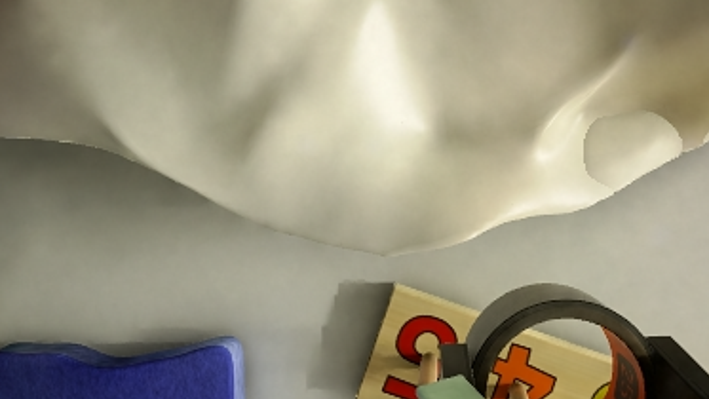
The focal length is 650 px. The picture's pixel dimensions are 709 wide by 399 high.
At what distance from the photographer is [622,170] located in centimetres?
25.0

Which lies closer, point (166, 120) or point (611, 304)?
point (166, 120)

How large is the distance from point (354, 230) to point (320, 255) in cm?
6.4

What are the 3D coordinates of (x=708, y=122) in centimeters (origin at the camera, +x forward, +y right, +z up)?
(24.7, 14.0, 3.0)

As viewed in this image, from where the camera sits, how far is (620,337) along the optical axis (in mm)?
143

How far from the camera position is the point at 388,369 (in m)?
0.28

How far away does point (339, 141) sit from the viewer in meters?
0.24

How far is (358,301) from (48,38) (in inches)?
6.24

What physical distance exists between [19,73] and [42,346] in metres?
0.14

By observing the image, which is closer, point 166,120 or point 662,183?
point 166,120

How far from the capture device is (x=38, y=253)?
0.32 m

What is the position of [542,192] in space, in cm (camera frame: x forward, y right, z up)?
(24.3, 7.2, 0.2)

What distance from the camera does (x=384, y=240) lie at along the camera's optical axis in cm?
23.4

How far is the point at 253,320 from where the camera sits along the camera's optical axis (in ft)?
1.00

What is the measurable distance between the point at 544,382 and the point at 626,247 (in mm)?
70

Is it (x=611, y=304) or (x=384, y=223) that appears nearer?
(x=384, y=223)

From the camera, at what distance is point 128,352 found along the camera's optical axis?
1.026 feet

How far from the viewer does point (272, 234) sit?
300mm

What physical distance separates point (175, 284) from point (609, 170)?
0.20 meters

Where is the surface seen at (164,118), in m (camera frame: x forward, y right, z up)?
(0.240, -0.067, 0.028)

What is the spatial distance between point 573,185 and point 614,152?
0.072 feet
